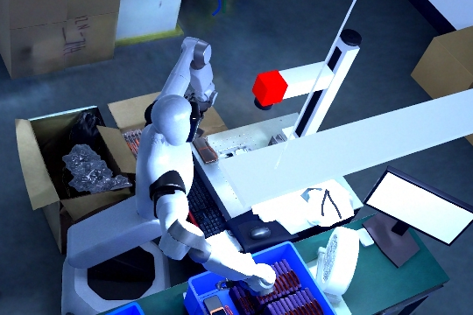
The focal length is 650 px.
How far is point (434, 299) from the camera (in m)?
3.827
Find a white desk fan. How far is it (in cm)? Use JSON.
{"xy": [335, 281], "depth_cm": 262.8}
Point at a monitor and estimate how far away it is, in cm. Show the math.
Position in the image: (431, 210)
Edges: (363, 202), (451, 244)
Apparent size = sqrt((451 - 363)^2 + (244 - 202)^2) = 98 px
Actual size ≈ 43.8 cm
Distance from the camera = focal length * actual size / apparent size = 650 * 43.8 / 98 = 290.5 cm
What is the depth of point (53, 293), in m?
3.305
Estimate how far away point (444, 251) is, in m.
4.071
